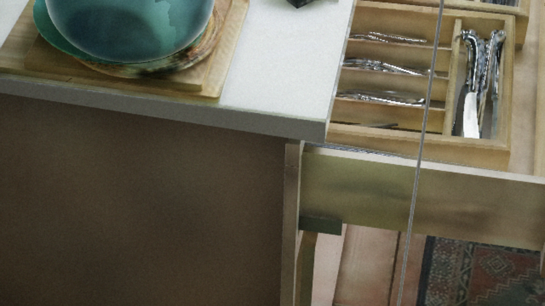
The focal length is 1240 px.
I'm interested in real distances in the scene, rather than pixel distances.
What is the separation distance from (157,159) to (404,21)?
0.50m

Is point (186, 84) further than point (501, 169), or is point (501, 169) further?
point (501, 169)

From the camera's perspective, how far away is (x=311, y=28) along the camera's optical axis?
161.6 centimetres

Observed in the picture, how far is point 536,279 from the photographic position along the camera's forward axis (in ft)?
8.21

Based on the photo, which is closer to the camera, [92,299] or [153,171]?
[153,171]

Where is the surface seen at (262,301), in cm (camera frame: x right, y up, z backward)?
(-1.4, -20.9, -174.6)

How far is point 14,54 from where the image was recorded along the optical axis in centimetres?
154.9

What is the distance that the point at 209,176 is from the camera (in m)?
1.59

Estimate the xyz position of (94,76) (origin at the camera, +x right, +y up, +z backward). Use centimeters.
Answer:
(-21.7, 9.3, -151.8)

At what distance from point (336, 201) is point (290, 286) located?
6.09 inches

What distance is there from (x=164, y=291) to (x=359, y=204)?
332 mm

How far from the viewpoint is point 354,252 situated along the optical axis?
255.3 cm

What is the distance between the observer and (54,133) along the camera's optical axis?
1.59 metres

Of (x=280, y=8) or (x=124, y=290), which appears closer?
(x=280, y=8)

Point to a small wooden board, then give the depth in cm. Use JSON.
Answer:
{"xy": [42, 61], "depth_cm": 152.4}

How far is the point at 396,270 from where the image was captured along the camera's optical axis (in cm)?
251.9

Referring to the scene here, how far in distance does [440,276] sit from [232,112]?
1.11 m

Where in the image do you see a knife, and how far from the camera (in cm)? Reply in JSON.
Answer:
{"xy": [458, 126], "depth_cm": 171.5}

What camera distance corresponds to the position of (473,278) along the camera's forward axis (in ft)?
8.20
